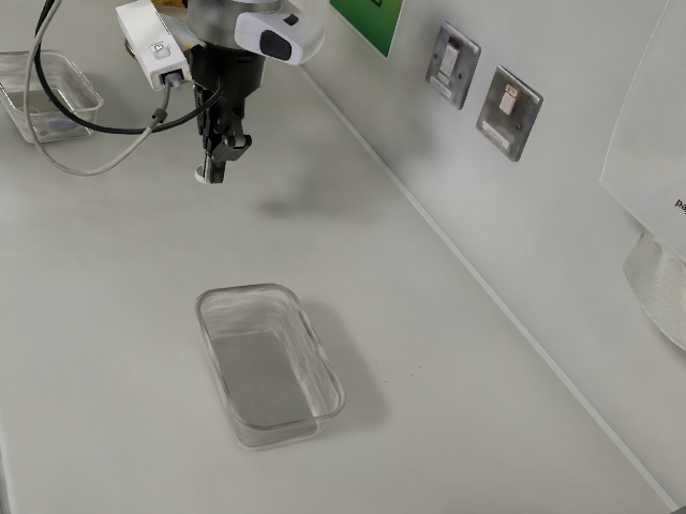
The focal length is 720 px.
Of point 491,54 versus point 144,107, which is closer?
point 491,54

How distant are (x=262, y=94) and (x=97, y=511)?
0.781m

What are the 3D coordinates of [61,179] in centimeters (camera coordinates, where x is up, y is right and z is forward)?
(9.7, -35.1, 90.1)

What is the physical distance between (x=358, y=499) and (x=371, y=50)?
0.698 meters

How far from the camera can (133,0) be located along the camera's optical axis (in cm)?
137.7

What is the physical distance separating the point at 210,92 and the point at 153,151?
273 millimetres

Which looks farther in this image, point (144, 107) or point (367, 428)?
point (144, 107)

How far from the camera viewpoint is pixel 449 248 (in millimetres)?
974

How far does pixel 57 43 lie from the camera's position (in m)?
1.175

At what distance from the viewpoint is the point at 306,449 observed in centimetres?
67.1

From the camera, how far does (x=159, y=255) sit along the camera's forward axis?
2.731 feet

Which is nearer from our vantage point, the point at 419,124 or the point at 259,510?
the point at 259,510

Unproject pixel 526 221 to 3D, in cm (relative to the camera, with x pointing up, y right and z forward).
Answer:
(4.2, 21.5, 84.8)

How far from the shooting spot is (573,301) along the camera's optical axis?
798 millimetres

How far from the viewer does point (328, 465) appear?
0.662m

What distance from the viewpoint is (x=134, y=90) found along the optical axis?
111.3 cm

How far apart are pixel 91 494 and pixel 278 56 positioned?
0.415m
